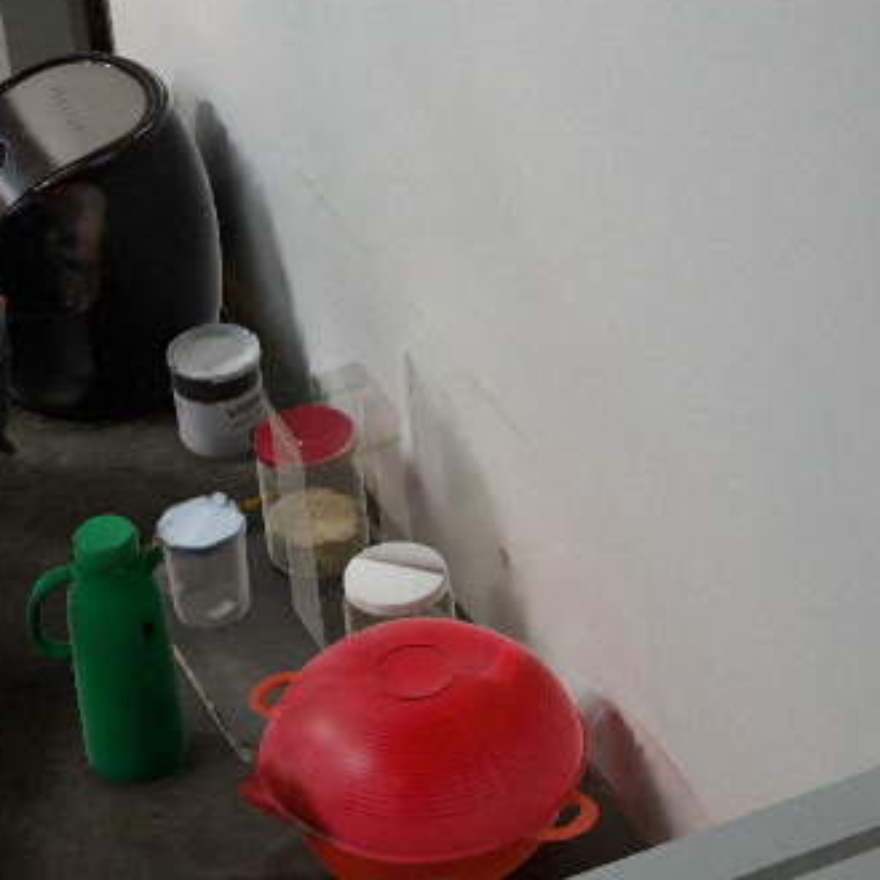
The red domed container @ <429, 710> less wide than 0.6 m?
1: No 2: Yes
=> 2
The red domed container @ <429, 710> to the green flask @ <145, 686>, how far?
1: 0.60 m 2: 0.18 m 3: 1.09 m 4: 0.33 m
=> 4
